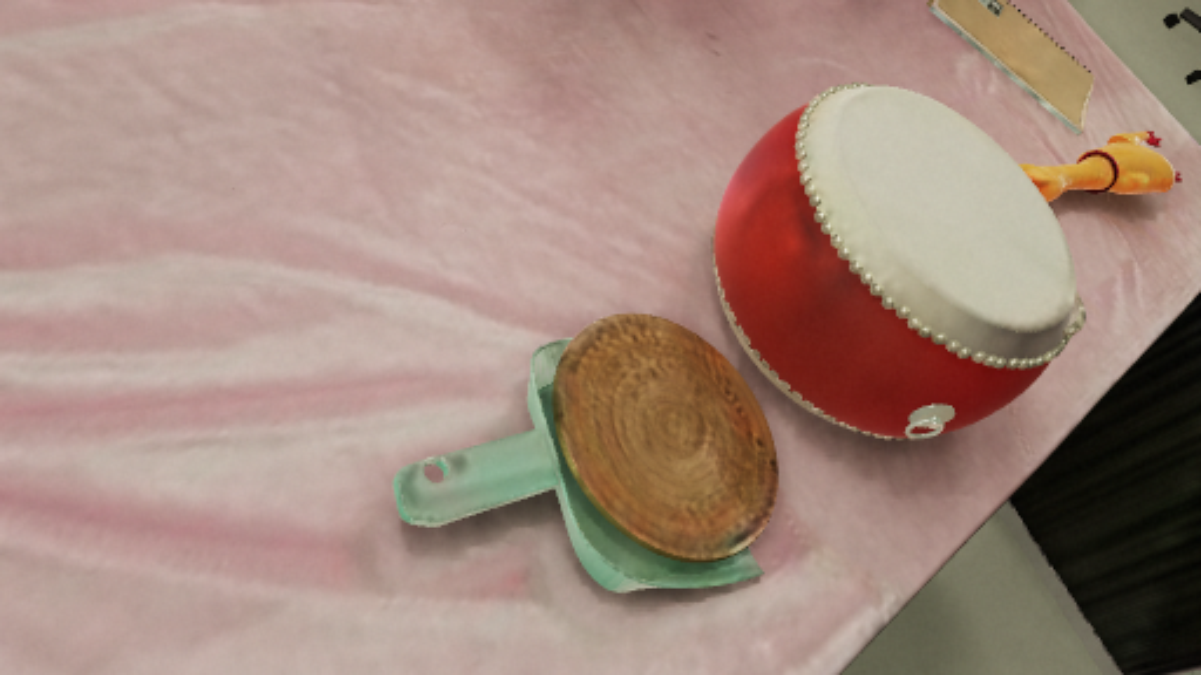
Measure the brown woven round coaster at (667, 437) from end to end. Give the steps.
Physical span ≈ 15.5 cm
Edges: (569, 342), (760, 534)
Span in the image = √((760 − 569)² + (534 − 342)²) = 271 px
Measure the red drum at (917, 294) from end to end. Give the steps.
Physical span ≈ 22.1 cm
Edges: (761, 138), (1018, 395)
Span in the image = √((1018 − 761)² + (395 − 138)²) = 363 px
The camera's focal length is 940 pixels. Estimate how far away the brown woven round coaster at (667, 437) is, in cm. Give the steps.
Distance = focal length × physical span / span in the image = 940 × 15.5 / 271 = 53.8 cm
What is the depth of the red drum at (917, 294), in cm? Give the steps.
Distance = focal length × physical span / span in the image = 940 × 22.1 / 363 = 57.2 cm
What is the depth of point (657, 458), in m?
0.53
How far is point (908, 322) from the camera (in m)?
0.52
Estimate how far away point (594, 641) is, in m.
0.47
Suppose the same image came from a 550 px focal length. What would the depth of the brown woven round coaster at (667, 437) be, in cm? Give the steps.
Distance = focal length × physical span / span in the image = 550 × 15.5 / 271 = 31.5 cm
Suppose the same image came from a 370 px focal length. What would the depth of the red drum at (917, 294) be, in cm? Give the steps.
Distance = focal length × physical span / span in the image = 370 × 22.1 / 363 = 22.5 cm
